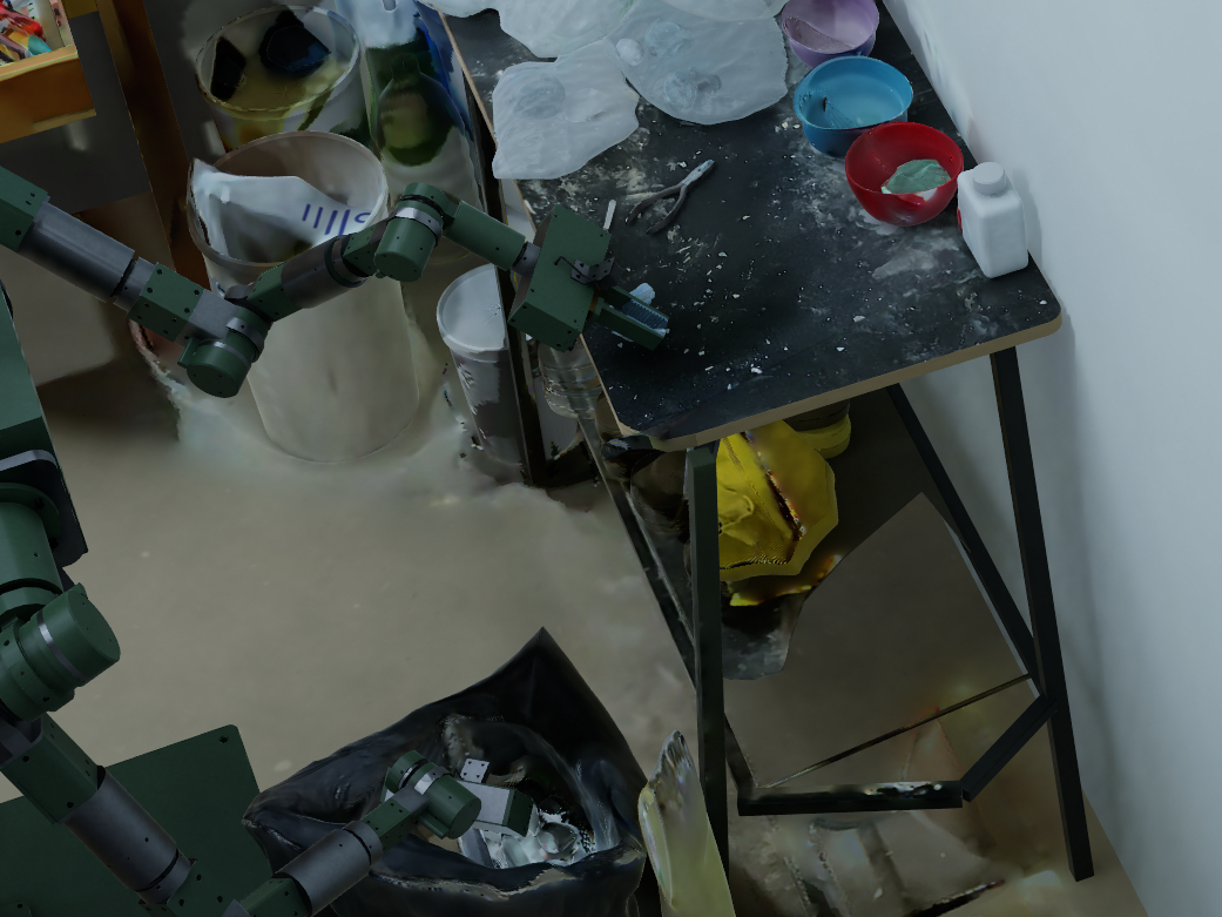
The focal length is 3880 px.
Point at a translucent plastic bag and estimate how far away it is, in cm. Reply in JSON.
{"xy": [592, 92], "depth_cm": 450.9}
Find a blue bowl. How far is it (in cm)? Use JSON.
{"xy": [878, 93], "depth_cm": 444.0}
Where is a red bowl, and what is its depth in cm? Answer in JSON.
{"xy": [868, 173], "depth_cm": 435.4}
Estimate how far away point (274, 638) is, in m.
5.248
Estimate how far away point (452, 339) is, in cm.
527.6
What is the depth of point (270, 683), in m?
5.188
